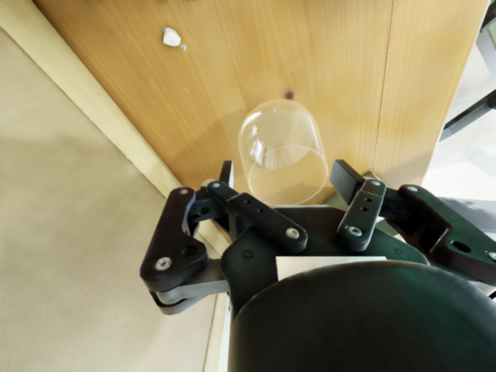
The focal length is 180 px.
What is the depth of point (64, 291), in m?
0.145
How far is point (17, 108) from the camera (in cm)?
14.1
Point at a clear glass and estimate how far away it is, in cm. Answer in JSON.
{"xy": [268, 164], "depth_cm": 24.7}
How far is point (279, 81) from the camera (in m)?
0.206
